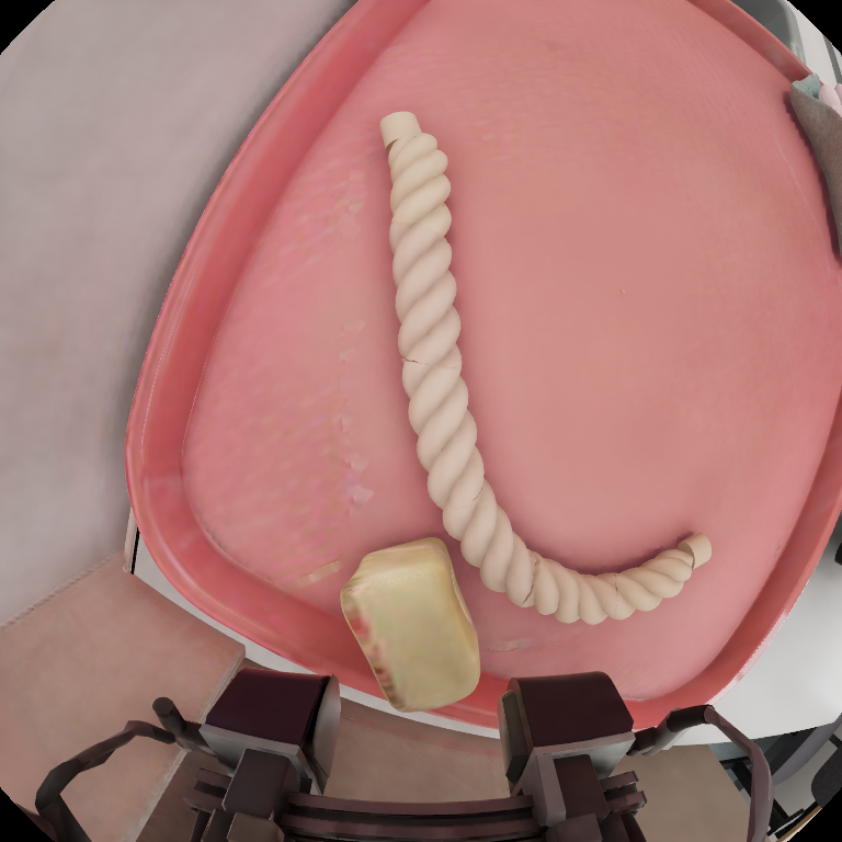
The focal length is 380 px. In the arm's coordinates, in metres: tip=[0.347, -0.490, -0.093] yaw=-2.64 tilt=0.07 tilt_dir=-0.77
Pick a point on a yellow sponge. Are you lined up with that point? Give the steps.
Yellow sponge: at (411, 657)
Where the gripper would land: (417, 678)
Offset right in the image ≈ -0.001 m
Offset up in the image ≈ 0.008 m
Image right, in the arm's axes = (cos(yaw), sin(yaw)) = (cos(-2.64), sin(-2.64)) = (-0.877, -0.481)
Image up, in the arm's axes = (-sin(yaw), cos(yaw)) = (0.481, -0.877)
Move = offset right · image right + offset up · image up = -0.001 · (-0.877, -0.481) + 0.008 · (0.481, -0.877) = (0.005, -0.007) m
New position = tip + move = (0.347, -0.490) + (0.005, -0.007) = (0.352, -0.497) m
Length of the move = √(0.005² + (-0.007)²) = 0.009 m
Lined up (within 0.02 m)? 0.009 < 0.02, so yes
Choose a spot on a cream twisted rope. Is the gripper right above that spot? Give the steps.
Cream twisted rope: at (437, 382)
Where the gripper would land: (417, 678)
Offset right in the image ≈ 0.005 m
Offset up in the image ≈ 0.086 m
Image right, in the arm's axes = (cos(yaw), sin(yaw)) = (cos(-2.64), sin(-2.64)) = (-0.877, -0.481)
Image up, in the arm's axes = (-sin(yaw), cos(yaw)) = (0.481, -0.877)
Move = offset right · image right + offset up · image up = 0.005 · (-0.877, -0.481) + 0.086 · (0.481, -0.877) = (0.037, -0.078) m
New position = tip + move = (0.347, -0.490) + (0.037, -0.078) = (0.384, -0.568) m
Length of the move = √(0.037² + (-0.078)²) = 0.086 m
Lined up (within 0.02 m)? 0.086 ≥ 0.02, so no
